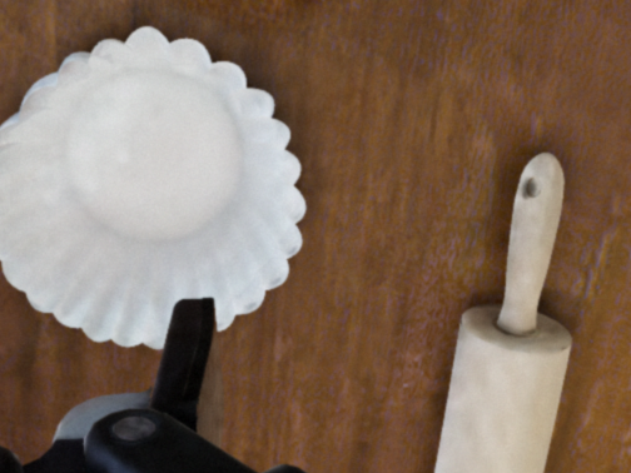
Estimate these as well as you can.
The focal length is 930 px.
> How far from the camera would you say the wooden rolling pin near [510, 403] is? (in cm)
About 46.7 cm
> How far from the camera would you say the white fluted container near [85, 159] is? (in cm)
About 46.9 cm
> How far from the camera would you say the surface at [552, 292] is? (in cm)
About 51.0 cm
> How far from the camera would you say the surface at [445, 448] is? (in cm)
About 50.1 cm
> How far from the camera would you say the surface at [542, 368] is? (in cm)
About 46.1 cm
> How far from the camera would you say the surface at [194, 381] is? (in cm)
About 12.4 cm
